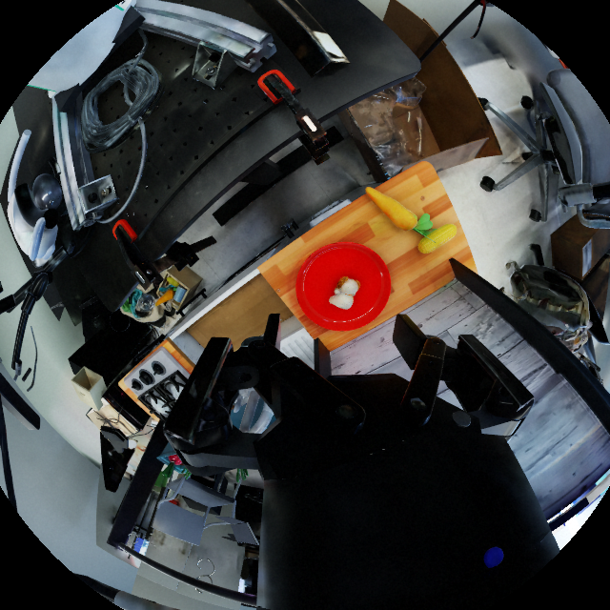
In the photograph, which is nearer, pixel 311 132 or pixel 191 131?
pixel 311 132

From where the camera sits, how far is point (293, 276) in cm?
47.2

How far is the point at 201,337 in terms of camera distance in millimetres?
654

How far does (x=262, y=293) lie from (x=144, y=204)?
37.1cm

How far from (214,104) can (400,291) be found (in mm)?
450

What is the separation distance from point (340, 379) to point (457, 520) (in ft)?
0.248

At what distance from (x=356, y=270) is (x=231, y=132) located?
12.81 inches

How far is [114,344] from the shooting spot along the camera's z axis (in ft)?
3.324

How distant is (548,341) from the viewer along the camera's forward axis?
18.6cm

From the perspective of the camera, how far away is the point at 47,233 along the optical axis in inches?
7.94

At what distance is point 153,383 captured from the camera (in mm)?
617

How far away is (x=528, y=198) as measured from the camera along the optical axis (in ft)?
2.679

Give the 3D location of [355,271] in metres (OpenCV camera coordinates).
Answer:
(0.097, -0.064, 0.456)

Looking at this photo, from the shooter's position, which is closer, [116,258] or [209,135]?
[209,135]

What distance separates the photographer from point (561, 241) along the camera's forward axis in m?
0.794

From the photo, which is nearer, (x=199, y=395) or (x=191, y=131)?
(x=199, y=395)

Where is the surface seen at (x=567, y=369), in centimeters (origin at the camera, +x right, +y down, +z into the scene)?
(29.7, 7.3, 15.3)

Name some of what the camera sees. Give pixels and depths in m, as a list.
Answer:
- yellow carrot [386, 207]: 0.378 m
- small white toy [347, 294]: 0.443 m
- yellow corn [444, 234]: 0.387 m
